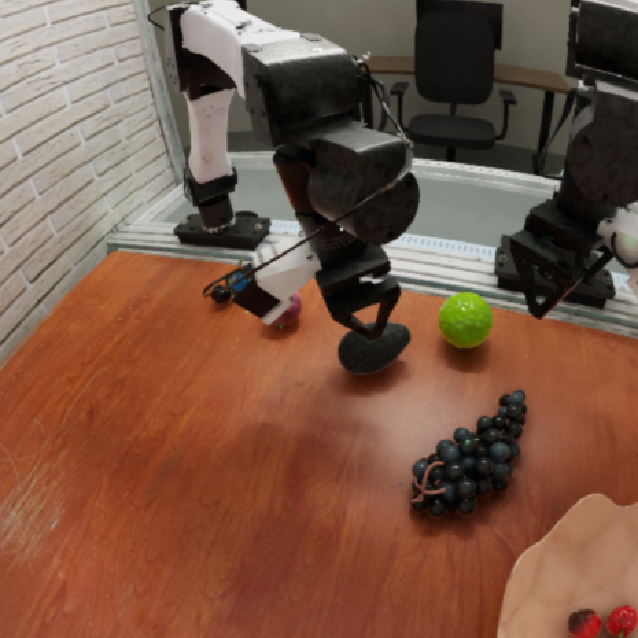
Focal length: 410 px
Q: Distance of the green round fruit at (465,329) from the lens (centimeters)?
A: 46.8
Q: Do you think the spot at pixel (620,124) or the spot at pixel (28,538) is closer to the camera?
A: spot at pixel (620,124)
Q: The spot at pixel (611,620) — depth (centimeters)?
A: 22.4
Q: The spot at pixel (298,206) from the green round fruit at (465,329), distance (centimeters)?
A: 25.7
Q: Taking the spot at pixel (474,549) as the reference, how far behind it is the spot at pixel (472,136) in depth (centimeters)?
A: 155.3
